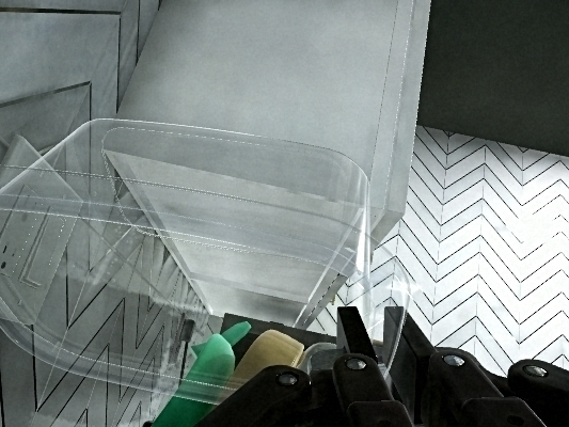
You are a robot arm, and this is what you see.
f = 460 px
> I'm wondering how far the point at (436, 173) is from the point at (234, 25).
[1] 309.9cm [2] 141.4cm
2
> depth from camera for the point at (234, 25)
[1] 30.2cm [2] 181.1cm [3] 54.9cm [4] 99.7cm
3
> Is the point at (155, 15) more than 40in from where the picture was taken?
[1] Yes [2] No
2
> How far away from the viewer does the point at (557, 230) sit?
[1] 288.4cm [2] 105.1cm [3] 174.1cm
3
